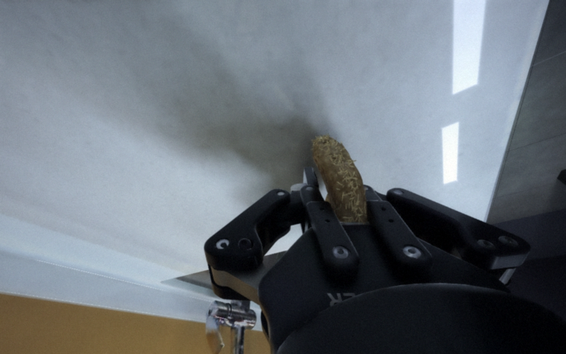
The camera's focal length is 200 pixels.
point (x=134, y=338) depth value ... 404 mm.
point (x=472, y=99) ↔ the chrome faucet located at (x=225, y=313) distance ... 532 mm.
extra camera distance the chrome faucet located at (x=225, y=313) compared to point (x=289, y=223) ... 318 mm.
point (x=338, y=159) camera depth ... 109 mm.
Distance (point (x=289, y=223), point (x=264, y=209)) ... 27 mm.
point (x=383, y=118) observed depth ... 138 mm.
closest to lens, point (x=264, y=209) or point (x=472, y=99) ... Point (x=264, y=209).
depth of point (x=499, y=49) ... 107 mm.
